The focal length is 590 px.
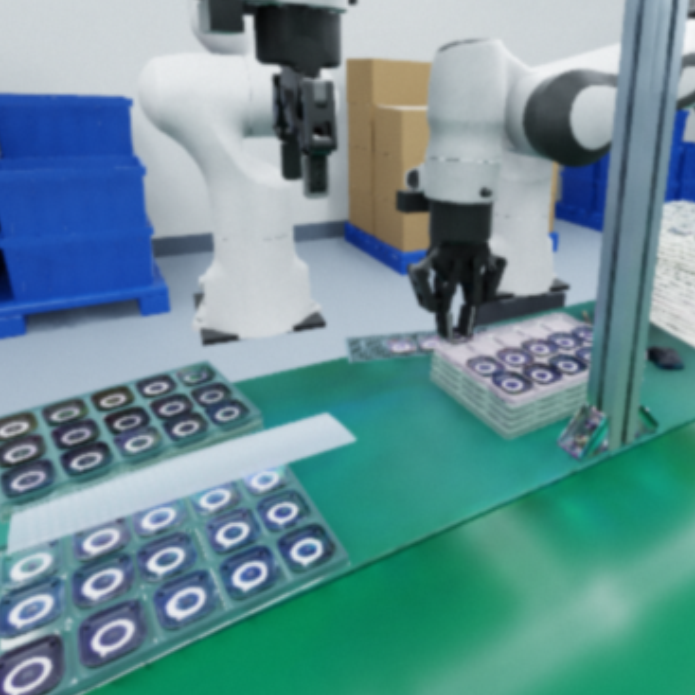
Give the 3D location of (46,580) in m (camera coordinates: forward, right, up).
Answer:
(0.521, -0.199, -0.156)

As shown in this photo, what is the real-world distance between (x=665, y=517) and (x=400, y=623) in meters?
0.252

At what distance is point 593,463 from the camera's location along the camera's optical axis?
1.914 ft

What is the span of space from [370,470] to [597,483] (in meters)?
0.222

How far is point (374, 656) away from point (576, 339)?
456 millimetres

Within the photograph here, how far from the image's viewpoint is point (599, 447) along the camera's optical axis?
0.589 m

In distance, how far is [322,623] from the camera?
469 mm

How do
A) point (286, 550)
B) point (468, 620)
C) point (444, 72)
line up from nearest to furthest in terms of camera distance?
point (468, 620) → point (286, 550) → point (444, 72)

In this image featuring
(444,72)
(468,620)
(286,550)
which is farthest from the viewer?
(444,72)

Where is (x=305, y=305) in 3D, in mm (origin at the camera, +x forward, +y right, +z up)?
(951, -49, 74)

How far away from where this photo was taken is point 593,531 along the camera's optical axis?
509 millimetres

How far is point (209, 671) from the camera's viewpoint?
45.1cm

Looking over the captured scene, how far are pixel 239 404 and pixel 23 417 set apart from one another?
0.686 feet

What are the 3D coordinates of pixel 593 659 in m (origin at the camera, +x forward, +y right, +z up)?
(0.409, 0.172, -0.207)

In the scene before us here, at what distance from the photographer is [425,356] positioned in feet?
2.695

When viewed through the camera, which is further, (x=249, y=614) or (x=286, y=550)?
(x=286, y=550)

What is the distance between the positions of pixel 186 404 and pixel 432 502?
0.307m

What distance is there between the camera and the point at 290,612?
482 mm

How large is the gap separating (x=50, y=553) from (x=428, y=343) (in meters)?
0.476

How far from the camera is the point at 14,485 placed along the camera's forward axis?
2.025 feet

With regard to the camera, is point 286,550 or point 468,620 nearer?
point 468,620

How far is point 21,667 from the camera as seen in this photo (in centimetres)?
46.1
